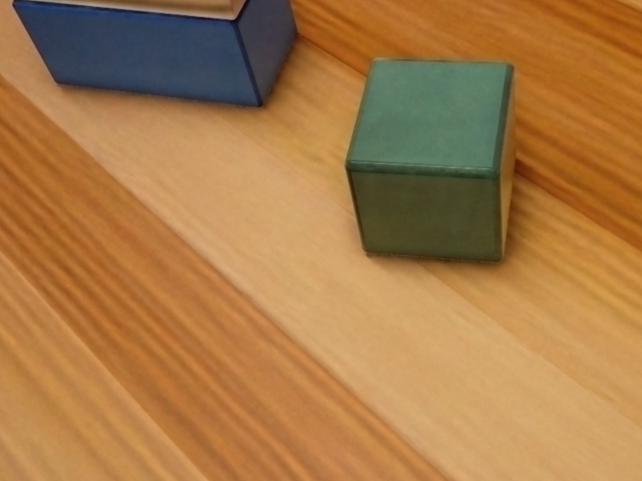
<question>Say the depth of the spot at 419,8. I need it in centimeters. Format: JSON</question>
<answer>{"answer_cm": 24.0}</answer>
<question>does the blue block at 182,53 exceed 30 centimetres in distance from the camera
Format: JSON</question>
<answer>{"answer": false}</answer>
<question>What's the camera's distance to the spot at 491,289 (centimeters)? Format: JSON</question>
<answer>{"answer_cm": 18.7}</answer>
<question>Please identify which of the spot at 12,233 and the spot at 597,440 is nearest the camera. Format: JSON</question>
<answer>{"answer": "spot at 597,440"}</answer>
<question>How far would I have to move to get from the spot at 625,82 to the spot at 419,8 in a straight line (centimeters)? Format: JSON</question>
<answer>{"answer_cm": 5.8}</answer>
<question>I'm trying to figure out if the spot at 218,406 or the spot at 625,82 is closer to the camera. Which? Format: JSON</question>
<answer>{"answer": "spot at 218,406"}</answer>
